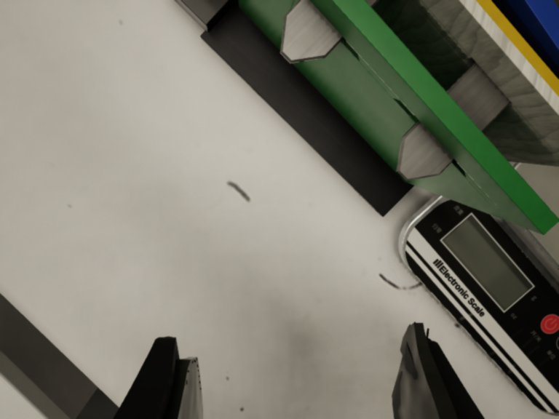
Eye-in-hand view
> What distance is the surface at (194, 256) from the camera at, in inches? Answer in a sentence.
The surface at (194, 256) sits 9.9 in from the camera.
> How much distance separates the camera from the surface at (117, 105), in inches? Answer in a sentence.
From the lens, the surface at (117, 105) is about 9.3 in away.
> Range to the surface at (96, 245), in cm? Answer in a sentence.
The camera sees the surface at (96, 245) at a depth of 24.7 cm.
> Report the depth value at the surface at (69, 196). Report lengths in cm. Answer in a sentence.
Looking through the camera, the surface at (69, 196) is about 24.2 cm away.
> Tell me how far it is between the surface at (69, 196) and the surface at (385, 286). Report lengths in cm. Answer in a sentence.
The straight-line distance between the surface at (69, 196) and the surface at (385, 286) is 17.5 cm.
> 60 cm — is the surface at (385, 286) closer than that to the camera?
yes
